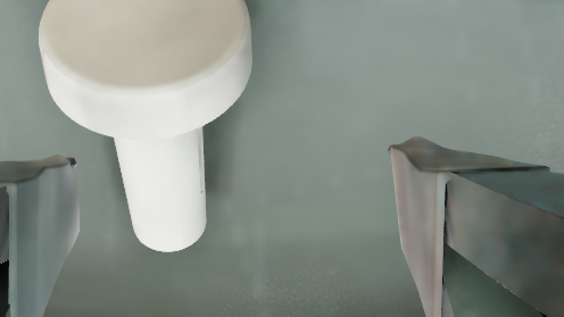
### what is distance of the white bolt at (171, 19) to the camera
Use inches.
6.7 inches

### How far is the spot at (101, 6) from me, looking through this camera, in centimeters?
17.2 centimeters

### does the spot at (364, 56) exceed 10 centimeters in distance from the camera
Yes

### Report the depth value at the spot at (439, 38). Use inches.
7.7 inches

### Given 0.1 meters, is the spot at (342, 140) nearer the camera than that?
No

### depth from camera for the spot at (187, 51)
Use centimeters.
16.5 centimeters

